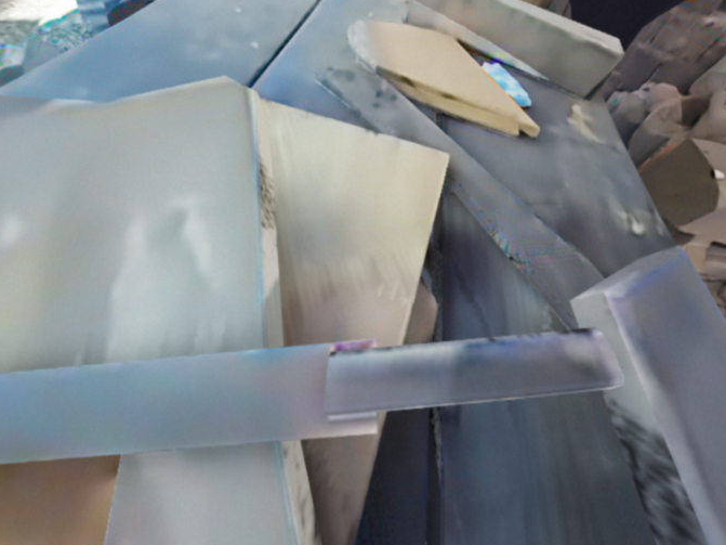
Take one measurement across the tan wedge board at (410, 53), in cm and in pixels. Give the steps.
Actual span ≈ 22.0 cm
Opposite edges: (348, 28), (508, 94)
Span in pixels = √((508 - 348)² + (94 - 28)²) = 173 px
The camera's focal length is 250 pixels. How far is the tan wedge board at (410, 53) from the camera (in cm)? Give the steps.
Distance = focal length × actual span / span in pixels = 250 × 22.0 / 173 = 31.8 cm
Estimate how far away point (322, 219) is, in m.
0.160
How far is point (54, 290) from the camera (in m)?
0.083
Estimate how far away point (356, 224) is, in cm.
16.0
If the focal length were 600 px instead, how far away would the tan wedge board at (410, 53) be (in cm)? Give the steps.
Distance = focal length × actual span / span in pixels = 600 × 22.0 / 173 = 76.3 cm
